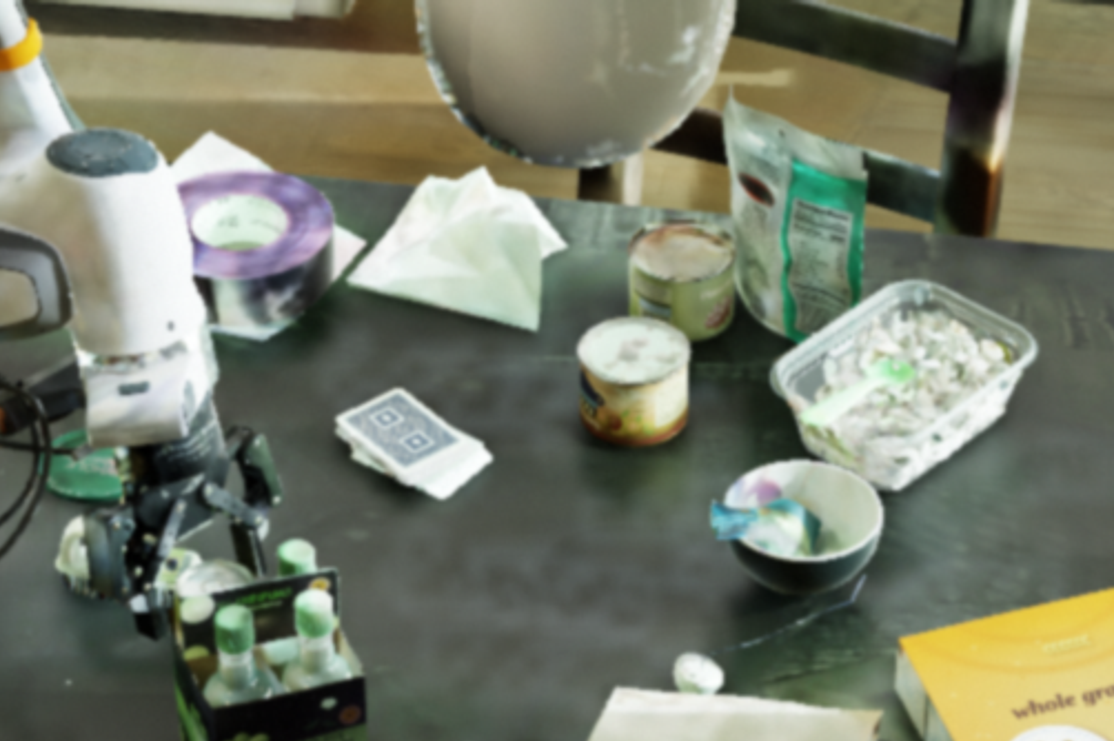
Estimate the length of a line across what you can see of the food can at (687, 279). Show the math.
Actual size ≈ 8.1 cm
Edge pixels: (630, 279), (733, 279)
Size in the image = 733 - 630 = 103 px
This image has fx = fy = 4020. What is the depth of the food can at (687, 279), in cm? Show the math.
Depth = focal length * actual size / size in the image = 4020 * 8.1 / 103 = 316.1 cm
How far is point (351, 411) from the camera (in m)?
3.079
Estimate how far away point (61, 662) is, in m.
2.886
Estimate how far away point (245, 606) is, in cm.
270.2
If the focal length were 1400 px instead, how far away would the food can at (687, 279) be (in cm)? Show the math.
Depth = focal length * actual size / size in the image = 1400 * 8.1 / 103 = 110.1 cm
